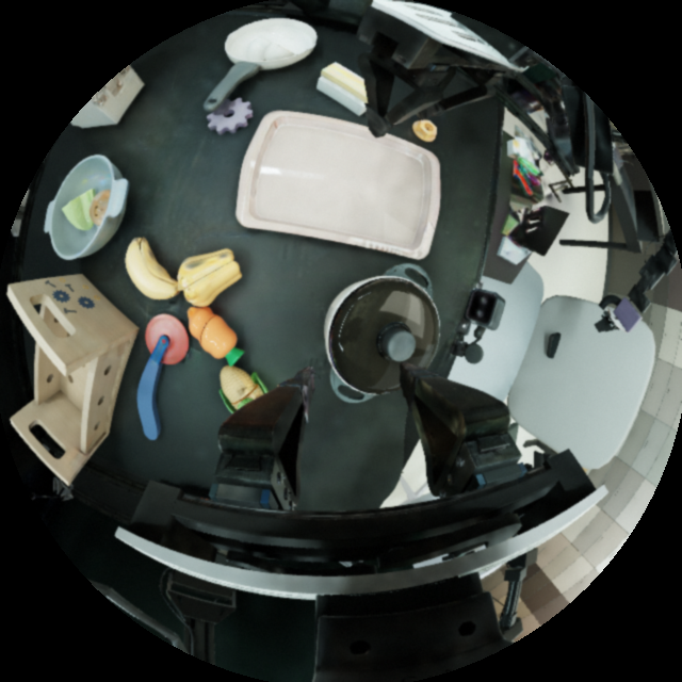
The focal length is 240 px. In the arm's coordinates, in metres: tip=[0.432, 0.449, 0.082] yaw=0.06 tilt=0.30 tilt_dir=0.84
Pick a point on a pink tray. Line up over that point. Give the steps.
Pink tray: pixel (313, 179)
Spot straight below the gripper: (339, 344)
Gap right in the image ≈ -0.007 m
Gap up in the image ≈ 0.164 m
Image right, in the arm's axes = (cos(yaw), sin(yaw)) = (cos(0.06), sin(0.06)) = (0.998, 0.060)
Image up, in the arm's axes = (-sin(yaw), cos(yaw)) = (-0.060, 0.998)
Move = gap right * image right + gap up * image up = -0.007 * (0.998, 0.060) + 0.164 * (-0.060, 0.998) = (-0.017, 0.163) m
New position = tip + move = (0.432, 0.449) + (-0.017, 0.163) = (0.415, 0.612) m
Distance to move = sqrt((-0.017)^2 + 0.163^2) = 0.164 m
Lined up before the move (within 0.02 m)? 0.164 >= 0.02, so no
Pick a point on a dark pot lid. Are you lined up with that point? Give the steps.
Dark pot lid: pixel (366, 351)
Spot straight below the gripper: (339, 344)
Gap right in the image ≈ 0.022 m
Gap up in the image ≈ -0.008 m
Image right, in the arm's axes = (cos(yaw), sin(yaw)) = (cos(0.06), sin(0.06)) = (0.998, 0.060)
Image up, in the arm's axes = (-sin(yaw), cos(yaw)) = (-0.060, 0.998)
Move = gap right * image right + gap up * image up = 0.022 * (0.998, 0.060) + (-0.008) * (-0.060, 0.998) = (0.022, -0.007) m
New position = tip + move = (0.432, 0.449) + (0.022, -0.007) = (0.454, 0.442) m
Distance to move = sqrt(0.022^2 + (-0.007)^2) = 0.023 m
Lined up (within 0.02 m)? 0.023 >= 0.02, so no
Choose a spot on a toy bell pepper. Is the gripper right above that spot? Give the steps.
Toy bell pepper: pixel (201, 295)
Spot straight below the gripper: (339, 344)
Gap right in the image ≈ -0.117 m
Gap up in the image ≈ 0.051 m
Image right, in the arm's axes = (cos(yaw), sin(yaw)) = (cos(0.06), sin(0.06)) = (0.998, 0.060)
Image up, in the arm's axes = (-sin(yaw), cos(yaw)) = (-0.060, 0.998)
Move = gap right * image right + gap up * image up = -0.117 * (0.998, 0.060) + 0.051 * (-0.060, 0.998) = (-0.120, 0.044) m
New position = tip + move = (0.432, 0.449) + (-0.120, 0.044) = (0.312, 0.493) m
Distance to move = sqrt((-0.120)^2 + 0.044^2) = 0.128 m
Lined up (within 0.02 m)? 0.128 >= 0.02, so no
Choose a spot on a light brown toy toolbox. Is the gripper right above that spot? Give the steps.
Light brown toy toolbox: pixel (87, 330)
Spot straight below the gripper: (339, 344)
Gap right in the image ≈ -0.245 m
Gap up in the image ≈ 0.041 m
Image right, in the arm's axes = (cos(yaw), sin(yaw)) = (cos(0.06), sin(0.06)) = (0.998, 0.060)
Image up, in the arm's axes = (-sin(yaw), cos(yaw)) = (-0.060, 0.998)
Move = gap right * image right + gap up * image up = -0.245 * (0.998, 0.060) + 0.041 * (-0.060, 0.998) = (-0.247, 0.026) m
New position = tip + move = (0.432, 0.449) + (-0.247, 0.026) = (0.185, 0.475) m
Distance to move = sqrt((-0.247)^2 + 0.026^2) = 0.248 m
Lined up (within 0.02 m)? 0.248 >= 0.02, so no
